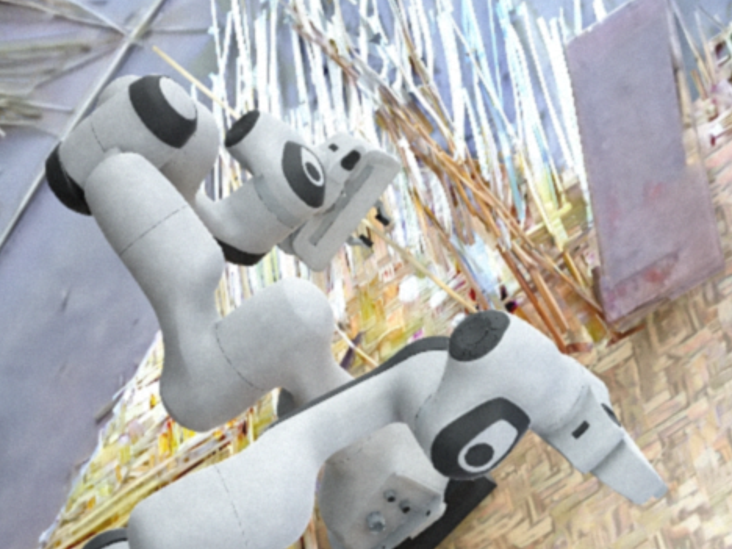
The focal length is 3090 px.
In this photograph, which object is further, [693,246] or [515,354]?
[693,246]

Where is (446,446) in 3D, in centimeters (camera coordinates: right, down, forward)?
(8.4, 17.8, 320.6)

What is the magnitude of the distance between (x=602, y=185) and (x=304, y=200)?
0.41 m

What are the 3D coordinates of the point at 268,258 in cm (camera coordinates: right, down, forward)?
(-14.7, -2.4, 465.7)

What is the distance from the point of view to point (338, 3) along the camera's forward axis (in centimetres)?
484.9

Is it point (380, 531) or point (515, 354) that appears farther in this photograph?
point (380, 531)

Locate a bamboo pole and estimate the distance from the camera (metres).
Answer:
[132, 38], 5.282 metres

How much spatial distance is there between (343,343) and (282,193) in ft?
0.96

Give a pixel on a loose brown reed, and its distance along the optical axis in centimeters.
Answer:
[485,197], 431.2 centimeters

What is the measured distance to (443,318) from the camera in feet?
14.15

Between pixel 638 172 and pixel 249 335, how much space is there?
2.084 feet

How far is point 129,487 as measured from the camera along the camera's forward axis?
4.60 m

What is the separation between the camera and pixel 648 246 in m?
4.05

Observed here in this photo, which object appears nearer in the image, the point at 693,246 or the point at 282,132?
the point at 693,246

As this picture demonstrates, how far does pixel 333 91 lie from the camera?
475.8cm

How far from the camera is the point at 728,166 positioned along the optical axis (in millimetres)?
4057

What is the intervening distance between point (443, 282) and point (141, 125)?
623mm

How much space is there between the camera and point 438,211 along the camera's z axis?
4429mm

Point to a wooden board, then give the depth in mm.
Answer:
(643, 265), 4032 mm

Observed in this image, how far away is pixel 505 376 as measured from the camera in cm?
318.7
